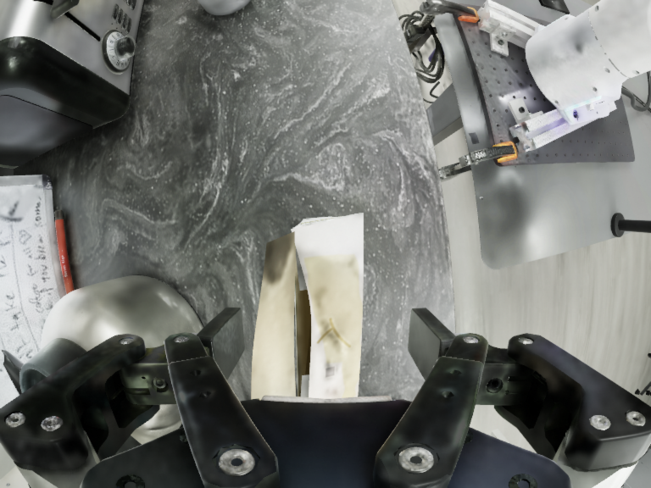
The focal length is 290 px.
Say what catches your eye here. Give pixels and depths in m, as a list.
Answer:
- red marker (61,250): 0.261 m

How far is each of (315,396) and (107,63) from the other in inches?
13.20

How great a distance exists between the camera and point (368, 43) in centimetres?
26.0

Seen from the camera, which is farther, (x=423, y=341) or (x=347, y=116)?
(x=347, y=116)

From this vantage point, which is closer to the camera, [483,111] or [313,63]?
[313,63]

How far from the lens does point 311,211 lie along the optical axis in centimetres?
27.5

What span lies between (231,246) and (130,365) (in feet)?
0.696

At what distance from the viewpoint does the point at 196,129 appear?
26.6 centimetres

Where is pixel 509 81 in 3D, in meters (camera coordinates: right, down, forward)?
(0.306, -0.270, 0.368)

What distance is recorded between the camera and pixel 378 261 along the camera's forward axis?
0.918 feet

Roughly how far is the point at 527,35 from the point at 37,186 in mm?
768

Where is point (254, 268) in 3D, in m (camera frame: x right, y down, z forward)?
(-0.069, 0.024, 0.279)

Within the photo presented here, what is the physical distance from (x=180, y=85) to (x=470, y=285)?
126.1 cm

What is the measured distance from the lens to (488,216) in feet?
1.324

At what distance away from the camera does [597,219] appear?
40.6cm

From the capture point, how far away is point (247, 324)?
0.283 m

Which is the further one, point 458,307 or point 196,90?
point 458,307

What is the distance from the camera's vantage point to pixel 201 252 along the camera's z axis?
0.276m
